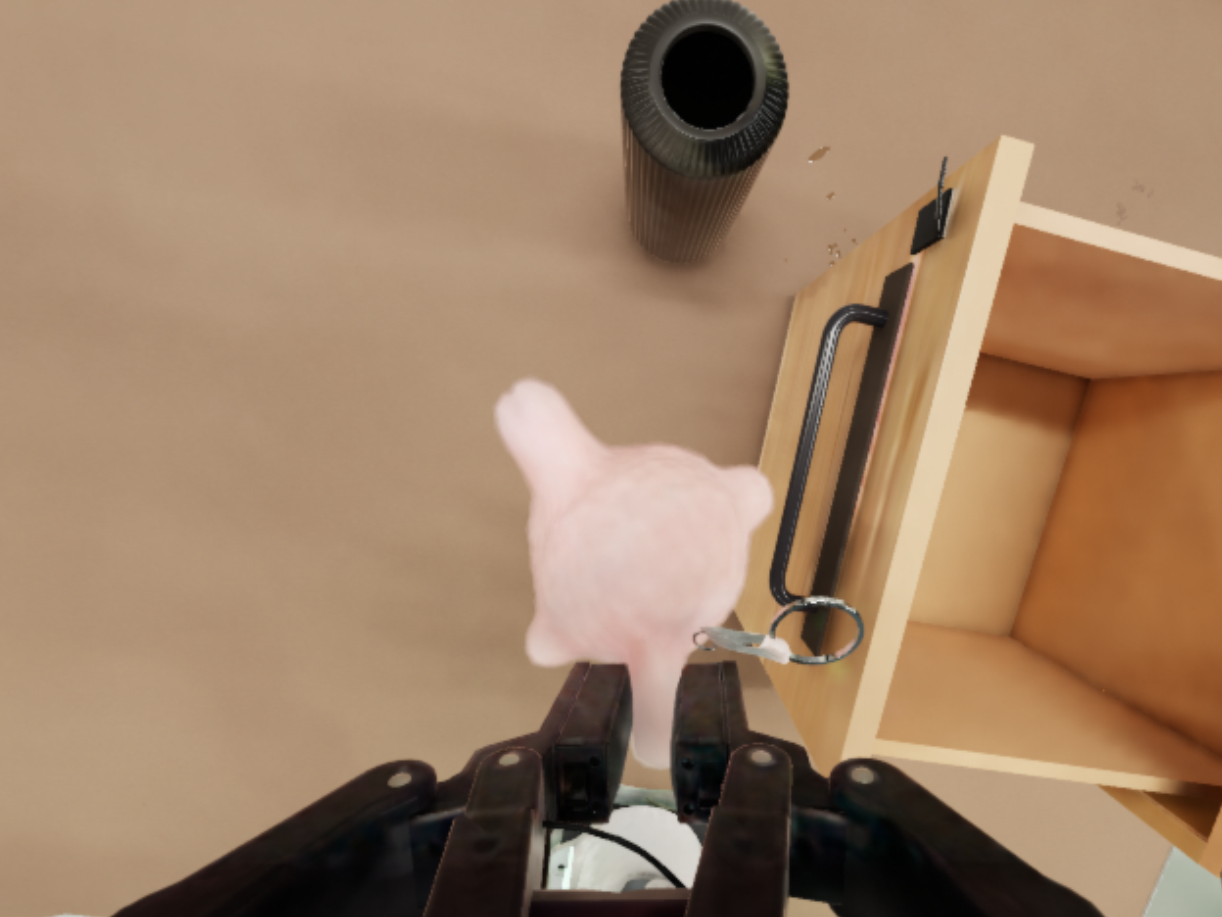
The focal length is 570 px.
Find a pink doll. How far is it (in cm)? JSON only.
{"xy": [637, 582], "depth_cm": 16.5}
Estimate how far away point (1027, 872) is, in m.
0.081
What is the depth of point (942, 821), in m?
0.092
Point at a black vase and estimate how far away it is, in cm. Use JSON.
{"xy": [709, 120], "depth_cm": 43.5}
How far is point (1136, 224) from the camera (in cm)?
55.9
